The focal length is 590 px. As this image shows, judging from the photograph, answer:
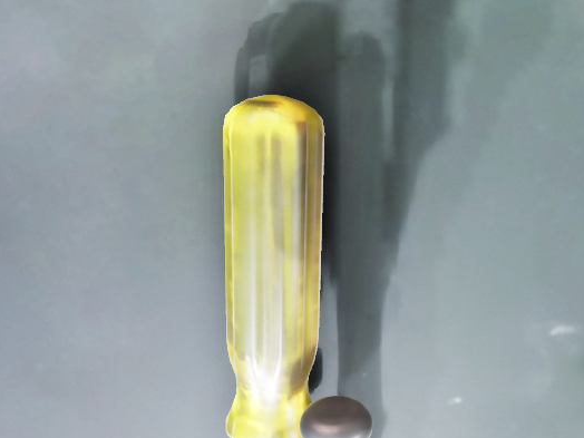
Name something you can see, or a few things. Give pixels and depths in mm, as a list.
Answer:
- long yellow handled screwdriver [280, 315]: 136 mm

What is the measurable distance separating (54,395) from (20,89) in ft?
0.272

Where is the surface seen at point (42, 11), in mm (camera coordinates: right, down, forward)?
(-56, -48, 147)

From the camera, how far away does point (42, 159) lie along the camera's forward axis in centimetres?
15.7

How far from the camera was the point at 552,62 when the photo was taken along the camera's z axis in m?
0.133

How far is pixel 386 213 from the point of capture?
0.148 m

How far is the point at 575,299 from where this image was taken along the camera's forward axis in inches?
5.76

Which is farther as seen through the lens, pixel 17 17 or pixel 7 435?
pixel 7 435

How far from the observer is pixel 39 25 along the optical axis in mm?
148

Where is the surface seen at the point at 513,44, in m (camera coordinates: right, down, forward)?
(0.053, -0.041, 0.133)

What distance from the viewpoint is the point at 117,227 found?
0.159m

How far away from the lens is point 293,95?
0.471 ft

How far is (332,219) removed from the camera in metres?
0.150

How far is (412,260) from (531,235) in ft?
0.102

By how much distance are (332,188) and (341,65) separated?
30mm

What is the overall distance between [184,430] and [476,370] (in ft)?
0.276

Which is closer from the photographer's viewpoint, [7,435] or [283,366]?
[283,366]
